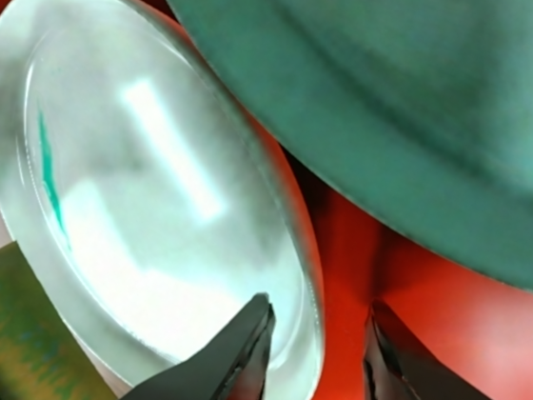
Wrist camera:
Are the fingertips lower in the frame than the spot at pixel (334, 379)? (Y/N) N
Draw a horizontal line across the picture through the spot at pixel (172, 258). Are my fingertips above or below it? below
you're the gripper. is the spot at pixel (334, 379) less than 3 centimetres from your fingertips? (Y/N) N
